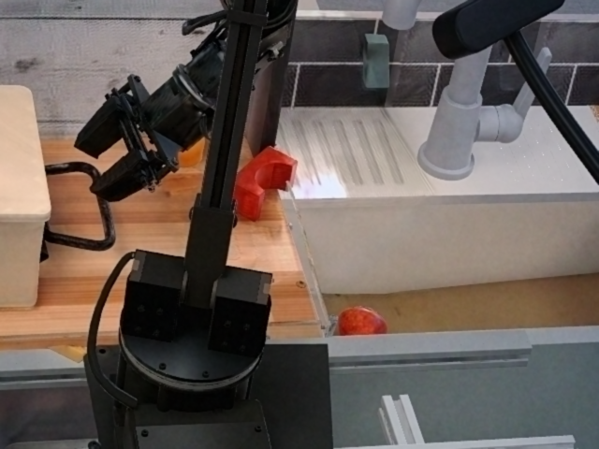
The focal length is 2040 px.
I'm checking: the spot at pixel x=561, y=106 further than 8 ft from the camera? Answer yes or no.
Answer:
no
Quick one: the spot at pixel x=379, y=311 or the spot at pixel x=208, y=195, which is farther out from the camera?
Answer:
spot at pixel x=379, y=311
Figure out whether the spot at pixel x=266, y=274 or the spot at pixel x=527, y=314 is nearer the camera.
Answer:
spot at pixel x=266, y=274
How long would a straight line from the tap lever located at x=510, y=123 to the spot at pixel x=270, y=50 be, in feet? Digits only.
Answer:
1.0
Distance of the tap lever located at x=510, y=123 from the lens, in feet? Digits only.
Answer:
5.6
